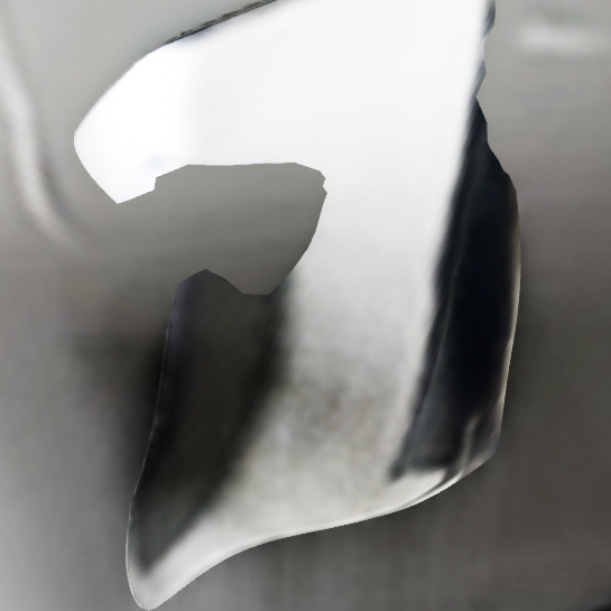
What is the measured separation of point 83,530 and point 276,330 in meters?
0.044

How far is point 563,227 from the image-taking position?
0.134 meters

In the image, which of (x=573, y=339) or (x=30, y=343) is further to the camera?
(x=573, y=339)

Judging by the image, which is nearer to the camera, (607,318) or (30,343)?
(30,343)

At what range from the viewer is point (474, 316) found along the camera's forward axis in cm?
13.2

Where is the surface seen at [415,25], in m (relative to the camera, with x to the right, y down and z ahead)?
(0.012, -0.031, 0.113)

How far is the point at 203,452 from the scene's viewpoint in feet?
0.438

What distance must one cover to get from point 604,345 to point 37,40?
0.090 meters

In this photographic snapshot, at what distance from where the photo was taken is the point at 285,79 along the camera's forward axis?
112 millimetres

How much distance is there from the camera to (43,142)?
0.112 meters

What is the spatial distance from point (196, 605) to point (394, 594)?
3.6 centimetres

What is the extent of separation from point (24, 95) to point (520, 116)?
0.059 metres

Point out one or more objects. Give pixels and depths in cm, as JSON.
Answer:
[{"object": "fabric scrap", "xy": [375, 378], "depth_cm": 12.5}]

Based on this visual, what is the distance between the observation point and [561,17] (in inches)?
4.67

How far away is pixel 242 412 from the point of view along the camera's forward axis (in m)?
0.132

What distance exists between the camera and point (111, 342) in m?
0.127

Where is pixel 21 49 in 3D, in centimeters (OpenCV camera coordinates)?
(-3.0, -2.6, 10.7)
